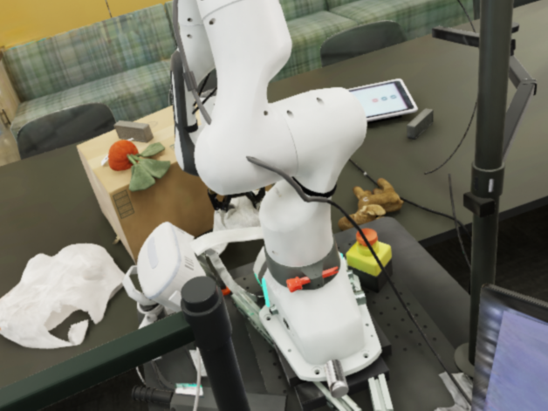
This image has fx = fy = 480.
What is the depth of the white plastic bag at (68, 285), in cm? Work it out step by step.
Physical span ≈ 32.1 cm
Edges: (22, 345), (100, 246)
Span in pixels = √((100 - 22)² + (345 - 246)²) = 126 px
Depth = focal length × physical span / span in pixels = 480 × 32.1 / 126 = 122.3 cm
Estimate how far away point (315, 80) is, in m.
2.159
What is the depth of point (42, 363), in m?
1.133
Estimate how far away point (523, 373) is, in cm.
45.7
